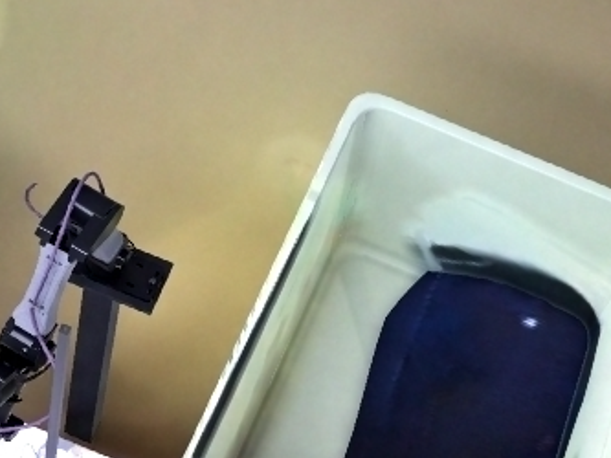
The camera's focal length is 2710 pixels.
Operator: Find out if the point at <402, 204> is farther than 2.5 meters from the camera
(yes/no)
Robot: Yes
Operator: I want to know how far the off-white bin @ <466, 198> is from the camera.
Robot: Around 5.28 meters
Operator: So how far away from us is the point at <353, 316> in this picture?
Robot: Around 5.51 meters
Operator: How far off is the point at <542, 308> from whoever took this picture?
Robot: Around 5.46 meters
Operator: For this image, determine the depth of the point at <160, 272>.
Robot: Around 4.63 meters
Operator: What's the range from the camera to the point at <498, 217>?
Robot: Around 5.30 meters
